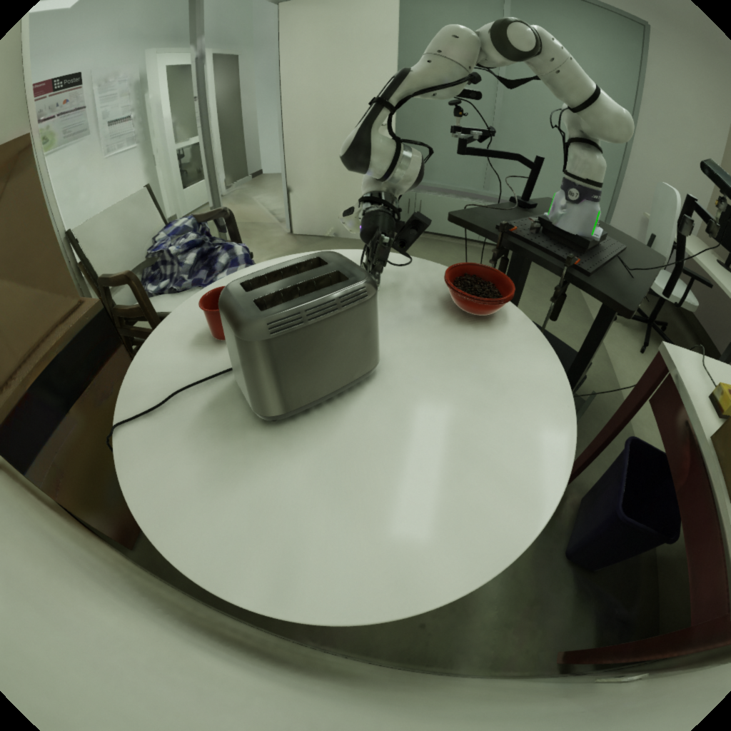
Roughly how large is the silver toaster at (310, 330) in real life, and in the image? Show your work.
Real span ≈ 23.1 cm
Edges: (230, 358), (378, 308)
Span in the image = √((378 - 230)² + (358 - 308)²) = 156 px
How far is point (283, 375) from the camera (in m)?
0.451
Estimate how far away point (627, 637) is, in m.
0.681
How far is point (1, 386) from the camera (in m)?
0.500
